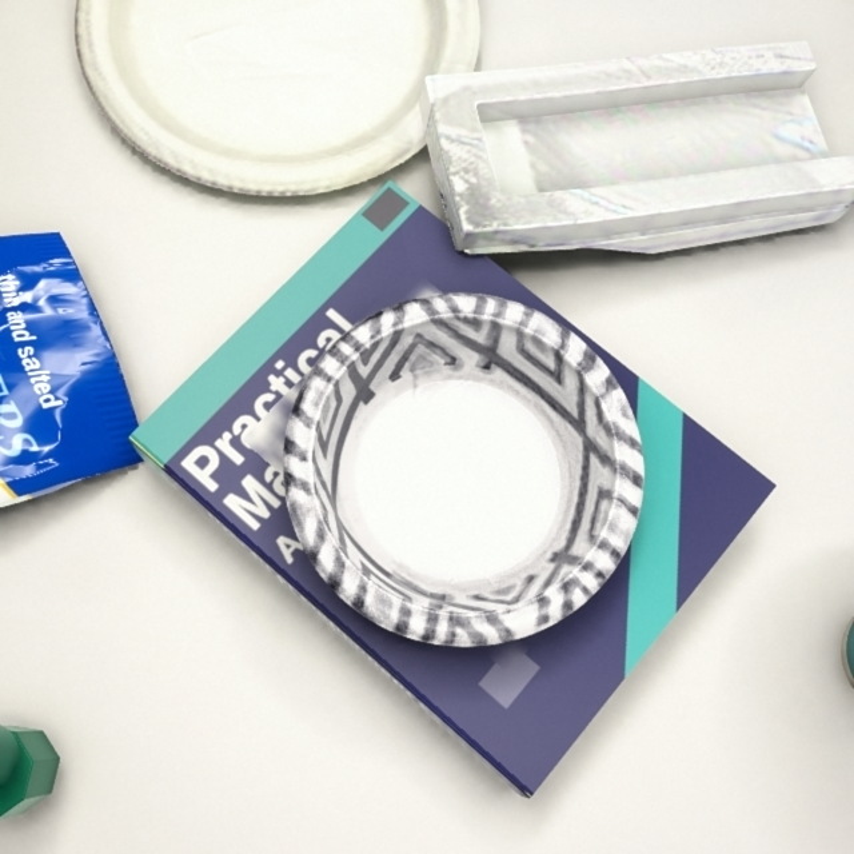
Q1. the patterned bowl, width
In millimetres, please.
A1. Around 151 mm.

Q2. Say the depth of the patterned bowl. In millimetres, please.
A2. Around 462 mm.

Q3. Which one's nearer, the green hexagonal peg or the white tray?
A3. The green hexagonal peg.

